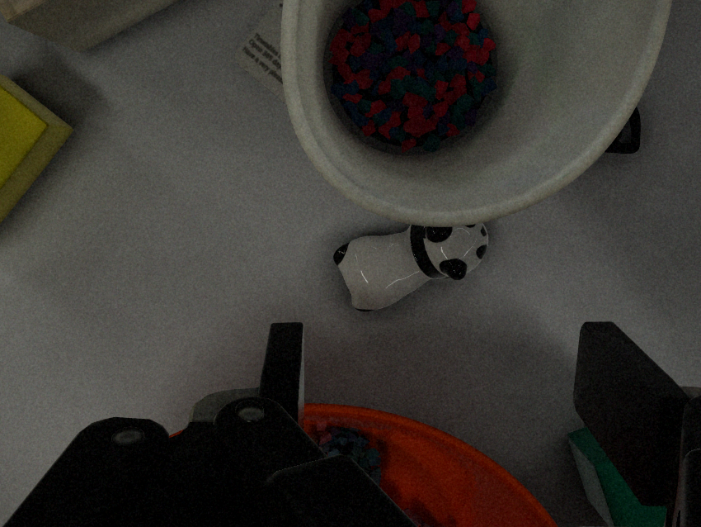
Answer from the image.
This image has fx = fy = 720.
Query: depth from camera for the panda toy at (363,272)
Result: 10 inches
Query: The spot at pixel (552,187) or the spot at pixel (35,125): which one is farther away from the camera?
Result: the spot at pixel (35,125)
Query: How far off is the spot at pixel (144,319) from whoever took this picture?
Result: 10 inches
Query: Could you tell me how far apart the panda toy at (363,272) and the spot at pixel (552,187) really are?
Result: 4 inches
Query: does the camera sit more than 20 inches from the spot at pixel (48,49)
Yes or no?
Result: no
